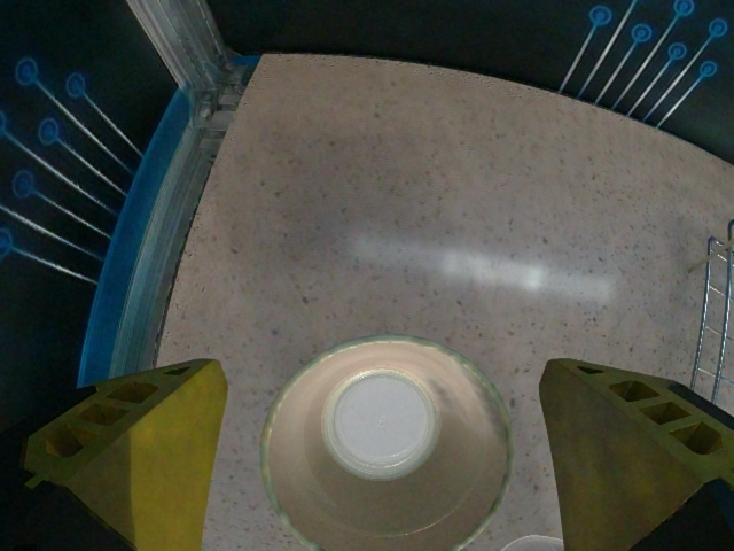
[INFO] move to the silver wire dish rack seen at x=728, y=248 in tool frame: 23.7cm right; 1.1cm up; 8.3cm forward
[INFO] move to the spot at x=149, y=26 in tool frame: 18.4cm left; 14.5cm up; 20.4cm forward
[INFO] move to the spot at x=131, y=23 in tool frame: 18.6cm left; 14.7cm up; 18.1cm forward
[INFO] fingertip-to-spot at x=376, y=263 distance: 12.5cm
